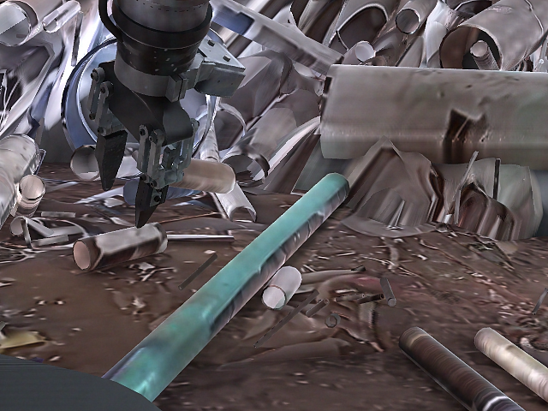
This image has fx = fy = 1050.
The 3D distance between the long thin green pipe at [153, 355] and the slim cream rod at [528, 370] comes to 25.1 cm.
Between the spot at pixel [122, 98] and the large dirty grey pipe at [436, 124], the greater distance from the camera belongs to the large dirty grey pipe at [436, 124].
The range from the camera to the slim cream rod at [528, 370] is 69.7 cm.
